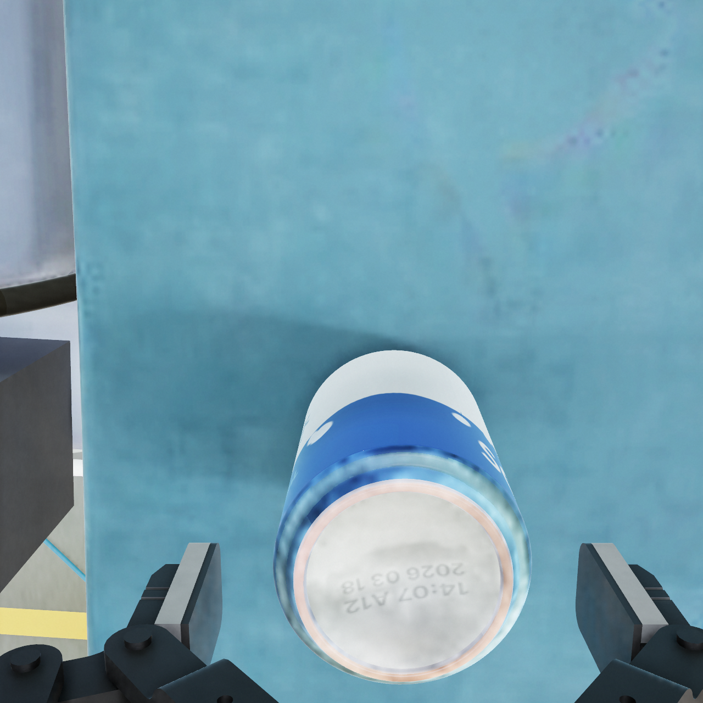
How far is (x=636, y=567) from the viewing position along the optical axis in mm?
184

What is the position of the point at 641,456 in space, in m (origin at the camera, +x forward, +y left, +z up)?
(0.304, -0.109, -0.040)

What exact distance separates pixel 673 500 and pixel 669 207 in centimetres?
11.1

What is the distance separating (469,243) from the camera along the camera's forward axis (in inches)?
11.29

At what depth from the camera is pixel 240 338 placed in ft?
0.97

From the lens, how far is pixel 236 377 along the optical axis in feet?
0.98

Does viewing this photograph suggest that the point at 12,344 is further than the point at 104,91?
Yes

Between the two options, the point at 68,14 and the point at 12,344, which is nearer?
the point at 68,14

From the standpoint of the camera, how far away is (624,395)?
29.9 centimetres

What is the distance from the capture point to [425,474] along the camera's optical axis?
18.6 cm

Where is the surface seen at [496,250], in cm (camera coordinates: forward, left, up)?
(28.7, -5.2, 3.6)

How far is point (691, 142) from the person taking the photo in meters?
0.28

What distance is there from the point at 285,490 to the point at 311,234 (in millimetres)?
98

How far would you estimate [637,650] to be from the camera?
0.510 ft

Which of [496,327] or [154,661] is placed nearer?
[154,661]

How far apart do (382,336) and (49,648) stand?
0.17 meters

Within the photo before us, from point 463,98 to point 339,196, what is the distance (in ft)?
0.18
